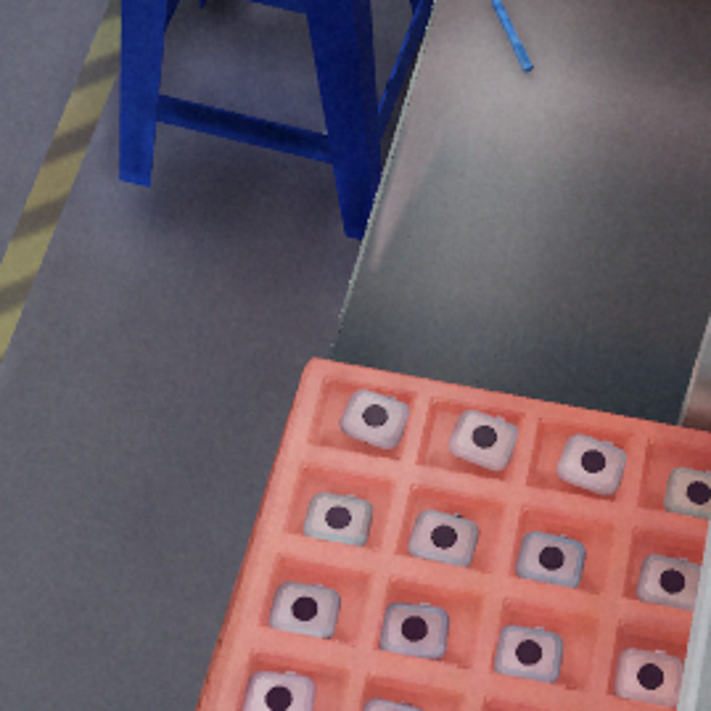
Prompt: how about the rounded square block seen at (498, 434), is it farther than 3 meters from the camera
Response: no

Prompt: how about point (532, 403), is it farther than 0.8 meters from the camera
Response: yes

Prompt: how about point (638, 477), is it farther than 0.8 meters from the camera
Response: yes

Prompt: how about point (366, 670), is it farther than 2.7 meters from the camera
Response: no

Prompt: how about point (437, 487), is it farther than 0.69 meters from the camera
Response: yes

